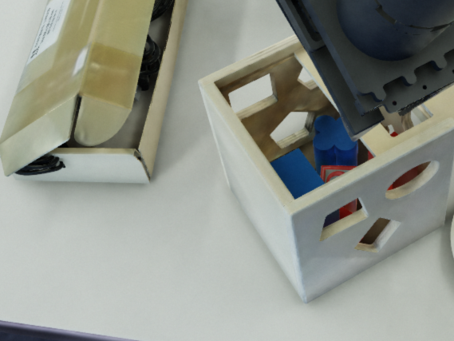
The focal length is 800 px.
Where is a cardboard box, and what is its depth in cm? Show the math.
Position in the image: (114, 13)
Opposite edges: (27, 59), (169, 89)
Size in pixels = √((169 - 27)² + (89 - 59)²) = 145 px
Actual size ≈ 12.8 cm
Distance = focal length · actual size / size in pixels = 800 · 12.8 / 145 = 70.6 cm
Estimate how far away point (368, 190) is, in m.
0.554
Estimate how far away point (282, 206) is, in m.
0.526
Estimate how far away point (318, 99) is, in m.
0.670
